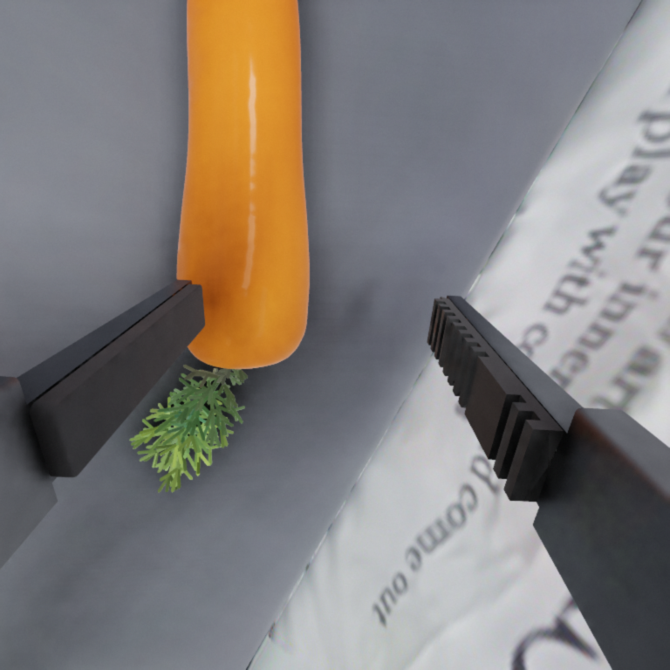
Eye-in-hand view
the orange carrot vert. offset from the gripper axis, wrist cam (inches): up: 1.1
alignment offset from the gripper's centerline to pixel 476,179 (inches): right: 2.5 and up: 1.2
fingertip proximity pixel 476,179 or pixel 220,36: pixel 220,36
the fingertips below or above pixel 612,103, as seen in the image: below
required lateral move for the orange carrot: left
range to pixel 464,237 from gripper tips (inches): 3.9
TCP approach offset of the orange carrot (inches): 0.7
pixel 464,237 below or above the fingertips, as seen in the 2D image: above
